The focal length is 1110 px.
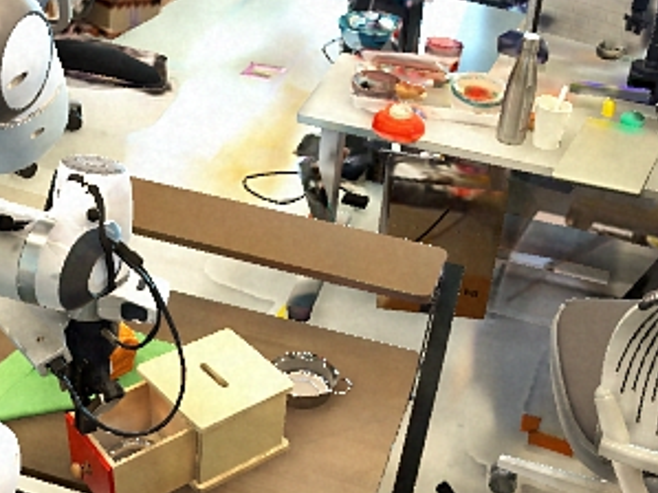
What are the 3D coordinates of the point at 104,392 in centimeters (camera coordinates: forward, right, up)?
(126.0, -25.5, -16.5)

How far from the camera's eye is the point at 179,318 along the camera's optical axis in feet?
5.702

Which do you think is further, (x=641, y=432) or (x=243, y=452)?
(x=641, y=432)

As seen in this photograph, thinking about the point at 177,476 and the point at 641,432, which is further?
the point at 641,432

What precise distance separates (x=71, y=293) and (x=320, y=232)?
71.0 cm

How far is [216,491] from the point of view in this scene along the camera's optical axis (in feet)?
4.692

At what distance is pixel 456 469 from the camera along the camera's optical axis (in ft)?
8.337

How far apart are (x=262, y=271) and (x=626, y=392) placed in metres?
1.404

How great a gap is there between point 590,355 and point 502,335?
85.1 centimetres

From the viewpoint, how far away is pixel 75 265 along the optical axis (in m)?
1.092

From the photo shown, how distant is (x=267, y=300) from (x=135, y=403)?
1.572m

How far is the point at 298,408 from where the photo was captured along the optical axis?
62.13 inches

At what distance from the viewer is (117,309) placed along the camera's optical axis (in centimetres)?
122.1

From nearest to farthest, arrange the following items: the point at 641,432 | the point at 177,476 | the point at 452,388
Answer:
the point at 177,476 → the point at 641,432 → the point at 452,388

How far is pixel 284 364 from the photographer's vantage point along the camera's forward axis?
5.375 ft

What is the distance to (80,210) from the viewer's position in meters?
1.125

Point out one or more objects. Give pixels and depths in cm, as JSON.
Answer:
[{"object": "wooden box", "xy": [223, 395], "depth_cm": 141.9}]

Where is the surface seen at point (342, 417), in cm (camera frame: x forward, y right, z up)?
(157.9, 1.8, -23.9)
